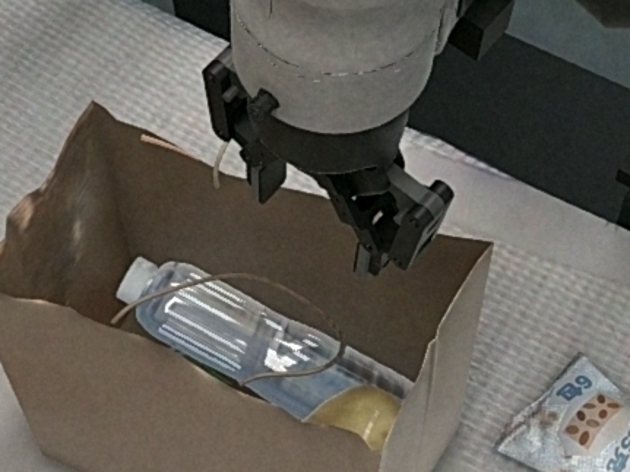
The brown paper bag at (89, 214) sits 0.968 metres from the camera.
Looking at the spot at (575, 307) and the spot at (367, 123), the camera sits closer to the spot at (367, 123).
As far as I can tell, the spot at (434, 141) is 1.216 metres from the camera.
Comparing how far the spot at (491, 18) and the spot at (0, 405) are from the camera, the nearer is the spot at (491, 18).
